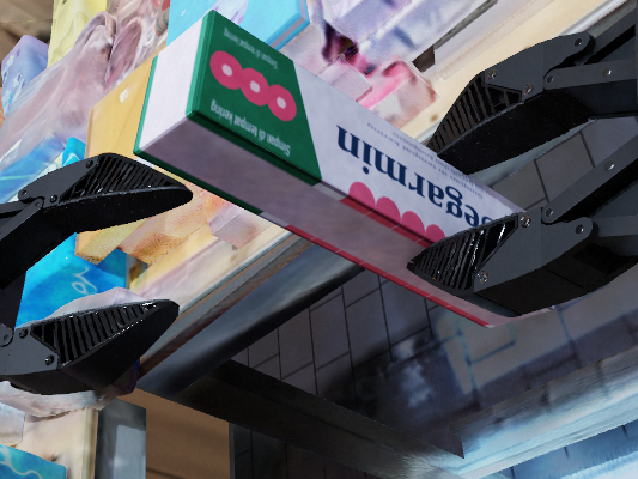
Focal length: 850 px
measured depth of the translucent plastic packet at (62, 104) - 0.924 m.
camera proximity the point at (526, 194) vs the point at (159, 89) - The point at (159, 89).
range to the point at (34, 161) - 0.909 m.
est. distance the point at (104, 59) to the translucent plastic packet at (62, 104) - 0.091 m.
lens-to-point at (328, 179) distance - 0.300 m.
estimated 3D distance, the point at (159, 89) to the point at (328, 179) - 0.066 m.
